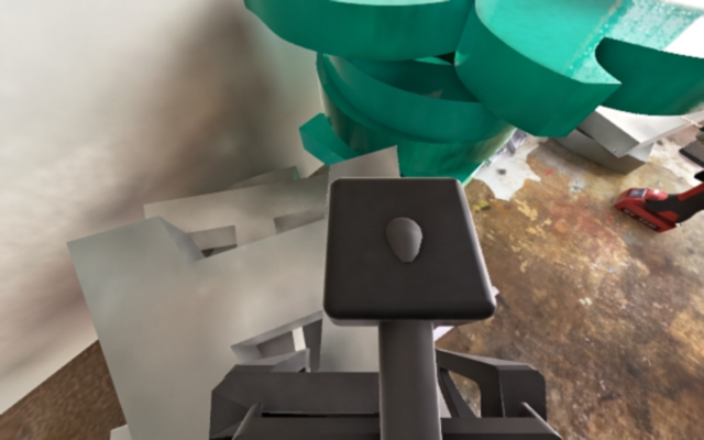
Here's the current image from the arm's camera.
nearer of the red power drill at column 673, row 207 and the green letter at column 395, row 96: The green letter.
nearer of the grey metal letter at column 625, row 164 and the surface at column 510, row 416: The surface at column 510, row 416.
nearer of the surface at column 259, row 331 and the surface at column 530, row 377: The surface at column 530, row 377.
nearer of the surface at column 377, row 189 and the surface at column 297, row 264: The surface at column 377, row 189.
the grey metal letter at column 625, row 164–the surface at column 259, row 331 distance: 90.9 cm.
